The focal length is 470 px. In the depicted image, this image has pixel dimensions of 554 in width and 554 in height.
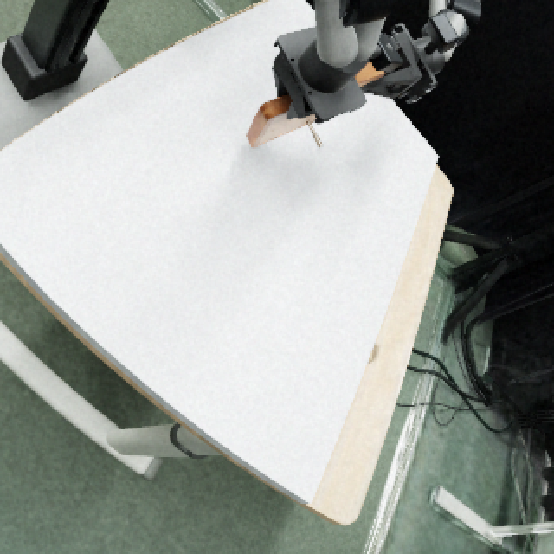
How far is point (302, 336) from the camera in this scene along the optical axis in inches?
22.90

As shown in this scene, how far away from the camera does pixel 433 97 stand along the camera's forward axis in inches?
63.83

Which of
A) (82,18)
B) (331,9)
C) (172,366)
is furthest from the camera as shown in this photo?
(82,18)

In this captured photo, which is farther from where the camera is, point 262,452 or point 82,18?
point 82,18

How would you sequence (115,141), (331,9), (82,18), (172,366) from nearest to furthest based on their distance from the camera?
(331,9) < (172,366) < (115,141) < (82,18)

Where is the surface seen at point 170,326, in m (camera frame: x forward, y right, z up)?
(0.479, -0.110, -0.052)

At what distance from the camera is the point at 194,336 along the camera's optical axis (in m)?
0.493

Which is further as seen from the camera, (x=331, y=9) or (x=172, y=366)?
(x=172, y=366)

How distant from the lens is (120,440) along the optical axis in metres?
0.860

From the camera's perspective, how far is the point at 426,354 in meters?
1.674

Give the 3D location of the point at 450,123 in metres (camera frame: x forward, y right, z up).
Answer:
(1.645, 0.664, 0.582)

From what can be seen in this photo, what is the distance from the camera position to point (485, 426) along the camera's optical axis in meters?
1.806

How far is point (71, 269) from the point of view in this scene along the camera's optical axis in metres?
0.431

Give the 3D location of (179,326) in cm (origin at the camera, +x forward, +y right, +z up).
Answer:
(48.5, -10.2, -5.3)

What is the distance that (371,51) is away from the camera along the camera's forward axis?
0.395 m

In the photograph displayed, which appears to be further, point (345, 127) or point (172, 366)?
point (345, 127)

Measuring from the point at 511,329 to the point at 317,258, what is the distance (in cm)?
164.4

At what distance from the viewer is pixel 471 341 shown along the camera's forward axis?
1.919 meters

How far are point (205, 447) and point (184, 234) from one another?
30.0 centimetres

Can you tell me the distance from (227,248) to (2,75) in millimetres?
741

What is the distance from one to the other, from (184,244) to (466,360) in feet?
5.475

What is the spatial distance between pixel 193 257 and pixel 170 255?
28mm

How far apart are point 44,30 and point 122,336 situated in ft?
2.252
